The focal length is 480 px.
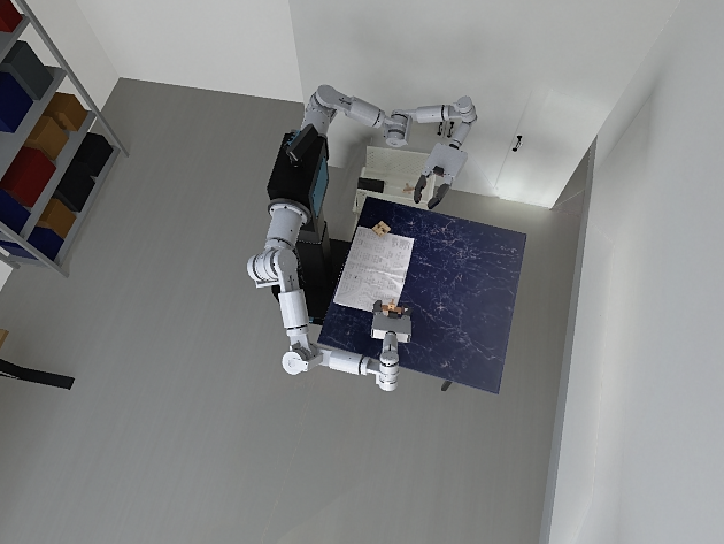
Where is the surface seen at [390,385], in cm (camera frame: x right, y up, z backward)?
(10.1, -40.8, -172.0)

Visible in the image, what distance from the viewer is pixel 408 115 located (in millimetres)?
2240

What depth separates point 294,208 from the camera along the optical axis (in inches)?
73.05

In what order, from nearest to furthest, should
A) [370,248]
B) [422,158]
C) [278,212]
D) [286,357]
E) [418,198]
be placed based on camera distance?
[286,357] < [278,212] < [418,198] < [370,248] < [422,158]

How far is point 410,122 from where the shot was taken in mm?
2226

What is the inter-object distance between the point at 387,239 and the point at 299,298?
29.09 inches

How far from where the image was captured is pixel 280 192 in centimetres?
186.1

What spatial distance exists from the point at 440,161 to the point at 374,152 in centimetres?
72.9

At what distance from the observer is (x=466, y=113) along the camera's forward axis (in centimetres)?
208.0

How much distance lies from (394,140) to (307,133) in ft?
1.928

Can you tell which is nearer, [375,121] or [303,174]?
[303,174]

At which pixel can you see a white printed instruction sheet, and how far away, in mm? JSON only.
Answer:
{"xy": [378, 280], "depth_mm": 2255}

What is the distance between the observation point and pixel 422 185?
2124mm

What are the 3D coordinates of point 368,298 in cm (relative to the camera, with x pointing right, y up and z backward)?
(2.9, -12.2, -221.4)

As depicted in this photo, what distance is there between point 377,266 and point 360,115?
0.688 m

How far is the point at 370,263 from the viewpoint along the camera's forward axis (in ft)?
7.513

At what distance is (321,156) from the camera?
1.956 m

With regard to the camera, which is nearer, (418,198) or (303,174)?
(303,174)
